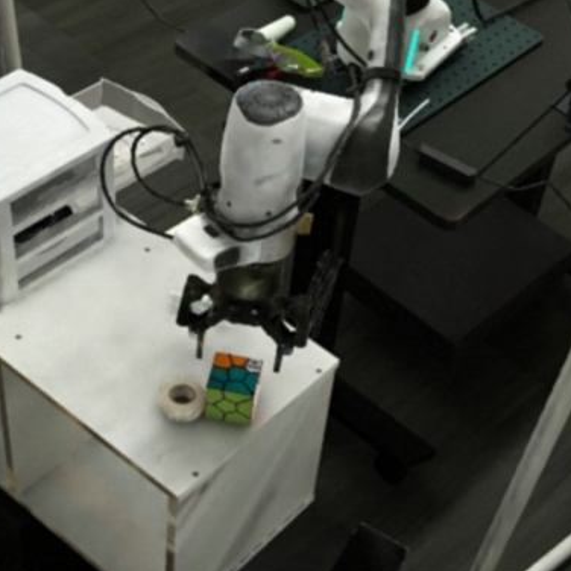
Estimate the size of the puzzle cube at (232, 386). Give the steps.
True size: about 7.9 cm
Endpoints: (226, 420), (239, 355)
Size in pixels = sqrt((239 - 226)^2 + (420 - 355)^2) = 66 px
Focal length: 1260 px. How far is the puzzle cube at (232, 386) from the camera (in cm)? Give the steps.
Distance = focal length * true size / size in pixels = 1260 * 7.9 / 66 = 150.8 cm
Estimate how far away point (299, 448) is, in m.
1.681
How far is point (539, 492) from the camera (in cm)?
251.6
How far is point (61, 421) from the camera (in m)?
1.748
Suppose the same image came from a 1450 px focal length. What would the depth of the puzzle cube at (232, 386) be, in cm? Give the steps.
Distance = focal length * true size / size in pixels = 1450 * 7.9 / 66 = 173.6 cm
